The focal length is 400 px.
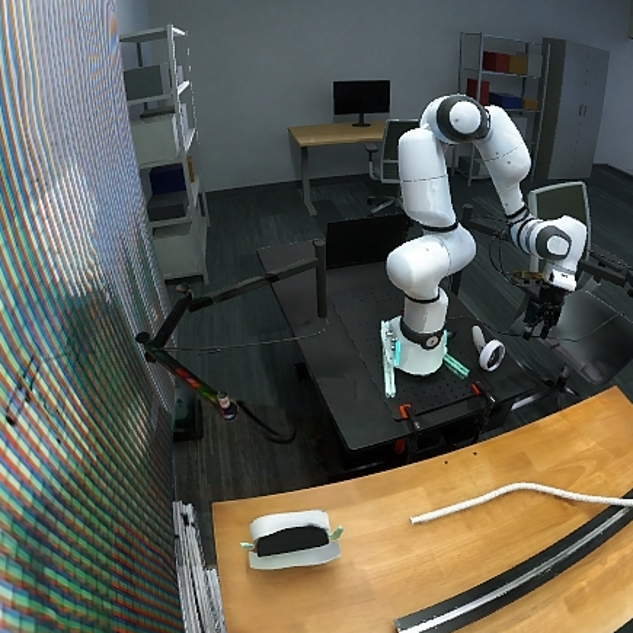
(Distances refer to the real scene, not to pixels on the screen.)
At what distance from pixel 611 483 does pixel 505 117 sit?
94.3 centimetres

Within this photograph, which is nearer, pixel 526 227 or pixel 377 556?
pixel 377 556

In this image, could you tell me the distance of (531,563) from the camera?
62.9 centimetres

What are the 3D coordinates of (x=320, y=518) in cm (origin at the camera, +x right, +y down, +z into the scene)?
(0.5, 40.1, 73.3)

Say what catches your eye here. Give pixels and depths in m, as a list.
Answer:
- white rope (427, 517): 0.791 m
- headset (313, 530): 0.702 m
- black grooved bar (568, 547): 0.636 m

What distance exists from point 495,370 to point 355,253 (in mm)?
730

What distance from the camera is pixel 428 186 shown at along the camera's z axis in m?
0.807

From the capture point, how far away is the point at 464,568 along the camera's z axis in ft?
2.289

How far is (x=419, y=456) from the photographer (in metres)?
1.648

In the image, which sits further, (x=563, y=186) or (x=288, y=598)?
(x=563, y=186)

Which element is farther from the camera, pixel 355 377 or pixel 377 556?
pixel 355 377

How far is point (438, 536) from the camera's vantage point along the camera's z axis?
76.6 cm

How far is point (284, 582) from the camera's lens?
2.321 ft

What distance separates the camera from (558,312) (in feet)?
3.259

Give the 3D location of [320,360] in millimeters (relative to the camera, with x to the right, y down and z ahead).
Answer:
(13, 133, 1223)

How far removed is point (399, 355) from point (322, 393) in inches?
9.35

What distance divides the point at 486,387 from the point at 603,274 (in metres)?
0.501

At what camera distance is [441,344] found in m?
1.073
